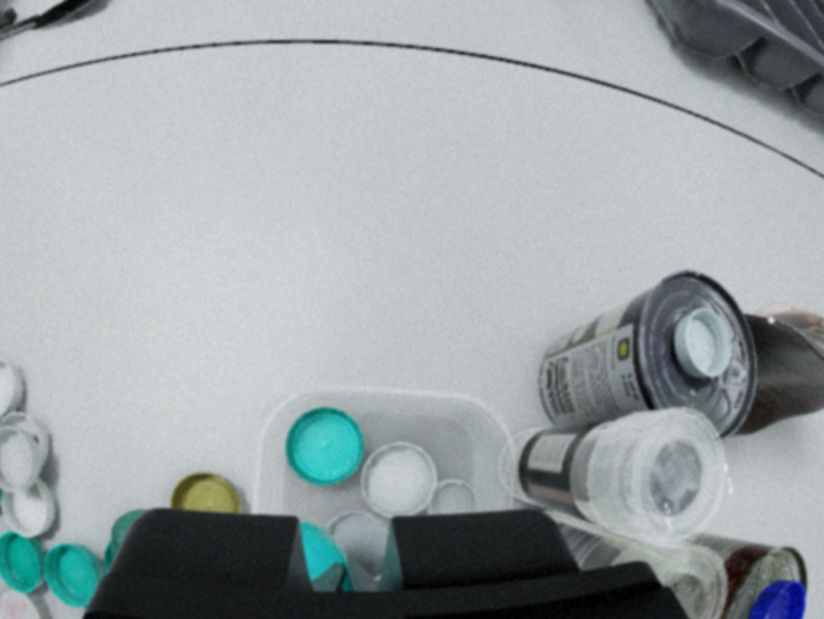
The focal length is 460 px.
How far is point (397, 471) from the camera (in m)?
0.242
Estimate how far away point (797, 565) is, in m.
0.136
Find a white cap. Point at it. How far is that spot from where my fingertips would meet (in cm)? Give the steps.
Where the fingertips would meet: pixel (344, 571), depth: about 14.9 cm
White cap: pixel (387, 476), depth: about 24.2 cm
Forward = object depth - fingertip depth = 24.2 - 14.9 = 9.3 cm
Right of the fingertips: about 2.2 cm
Down from the fingertips: about -1.0 cm
Total distance = sqrt(forward^2 + right^2 + down^2) = sqrt(9.3^2 + 2.2^2 + (-1.0)^2) = 9.6 cm
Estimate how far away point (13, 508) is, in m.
0.230
